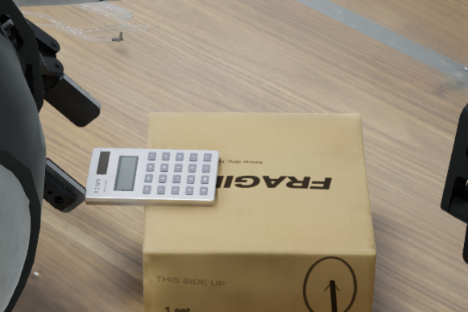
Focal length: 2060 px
Question: length the calculator please
Answer: around 0.09 m

Question: Depth comparison between the clear glasses and the calculator: which is farther?
Answer: the clear glasses

Question: Distance from the calculator at 135,181 to the clear glasses at 94,8?
Answer: around 0.30 m

